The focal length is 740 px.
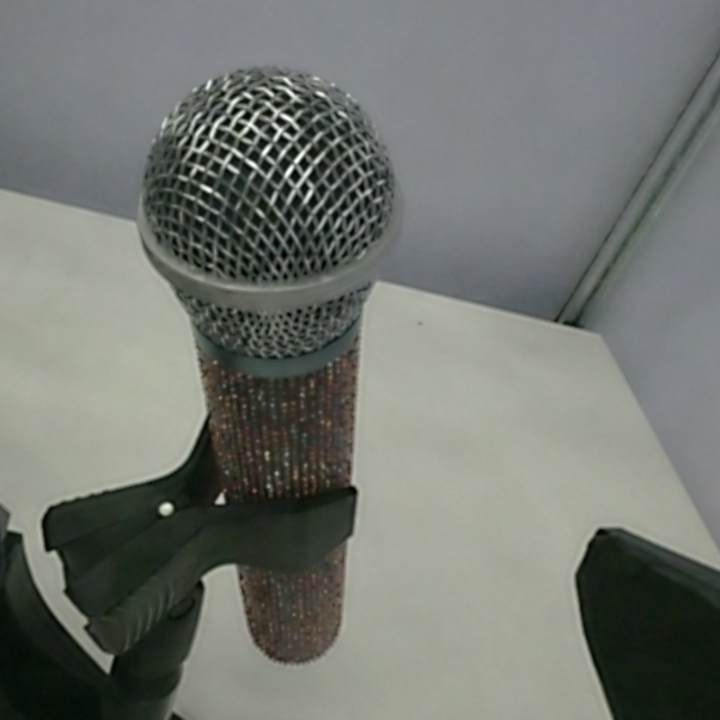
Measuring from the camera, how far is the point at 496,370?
0.729 m

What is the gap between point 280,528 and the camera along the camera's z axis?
19.4 centimetres

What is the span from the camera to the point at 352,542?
50.2 cm

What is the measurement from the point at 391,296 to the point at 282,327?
64.3cm

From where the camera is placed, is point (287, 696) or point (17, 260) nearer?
point (287, 696)

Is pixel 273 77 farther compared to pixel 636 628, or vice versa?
pixel 273 77

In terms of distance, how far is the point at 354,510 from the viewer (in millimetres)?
207

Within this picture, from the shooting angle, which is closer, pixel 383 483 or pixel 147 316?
pixel 383 483

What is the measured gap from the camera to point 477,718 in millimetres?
433

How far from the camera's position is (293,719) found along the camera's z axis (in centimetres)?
39.5

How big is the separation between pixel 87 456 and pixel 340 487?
1.083ft

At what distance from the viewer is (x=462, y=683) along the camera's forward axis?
44.7cm

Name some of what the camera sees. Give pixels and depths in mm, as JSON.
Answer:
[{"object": "red microphone", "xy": [297, 169], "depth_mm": 120}]

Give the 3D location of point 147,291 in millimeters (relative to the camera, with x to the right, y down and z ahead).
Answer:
(-190, -62, 646)

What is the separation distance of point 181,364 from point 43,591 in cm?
22.5

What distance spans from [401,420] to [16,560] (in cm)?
40.9

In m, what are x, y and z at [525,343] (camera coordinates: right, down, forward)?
(0.170, -0.017, 0.786)

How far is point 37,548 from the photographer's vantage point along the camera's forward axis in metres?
0.419
